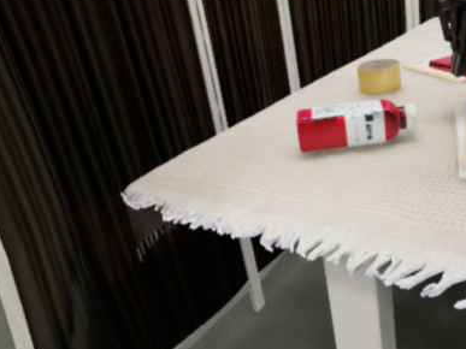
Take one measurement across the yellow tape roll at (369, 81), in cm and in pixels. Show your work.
Physical span ≈ 8.7 cm
Opposite edges: (357, 78), (400, 75)
Span in pixels = √((400 - 357)² + (78 - 75)²) = 43 px
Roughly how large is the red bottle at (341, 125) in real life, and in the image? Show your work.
Physical span ≈ 16.9 cm
Opposite edges: (297, 131), (405, 117)
Span in pixels = √((405 - 297)² + (131 - 117)²) = 109 px
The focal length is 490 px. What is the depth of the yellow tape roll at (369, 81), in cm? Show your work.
Distance = focal length · physical span / span in pixels = 490 · 8.7 / 43 = 99.1 cm
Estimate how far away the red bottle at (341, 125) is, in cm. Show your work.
Distance = focal length · physical span / span in pixels = 490 · 16.9 / 109 = 76.0 cm
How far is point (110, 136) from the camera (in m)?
1.044
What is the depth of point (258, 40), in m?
1.408
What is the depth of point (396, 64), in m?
1.022
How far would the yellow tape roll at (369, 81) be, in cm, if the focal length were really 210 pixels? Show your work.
Distance = focal length · physical span / span in pixels = 210 · 8.7 / 43 = 42.5 cm
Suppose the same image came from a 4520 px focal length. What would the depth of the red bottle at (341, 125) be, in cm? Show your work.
Distance = focal length · physical span / span in pixels = 4520 · 16.9 / 109 = 700.8 cm
